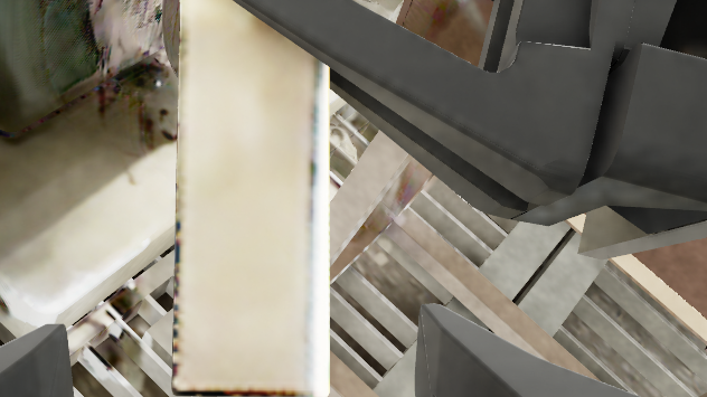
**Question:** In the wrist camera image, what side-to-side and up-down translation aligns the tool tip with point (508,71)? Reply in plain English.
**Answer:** Lining the jaws up with point (508,71) requires a translation of 4.1cm right and 3.2cm up.

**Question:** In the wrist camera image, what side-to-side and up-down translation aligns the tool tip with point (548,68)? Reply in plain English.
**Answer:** Lining the jaws up with point (548,68) requires a translation of 4.6cm right and 3.3cm up.

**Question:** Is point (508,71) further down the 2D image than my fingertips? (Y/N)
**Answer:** N.

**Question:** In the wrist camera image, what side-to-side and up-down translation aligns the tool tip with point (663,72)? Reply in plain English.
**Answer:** Lining the jaws up with point (663,72) requires a translation of 6.1cm right and 3.5cm up.

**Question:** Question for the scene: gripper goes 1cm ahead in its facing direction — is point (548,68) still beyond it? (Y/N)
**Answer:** Y.

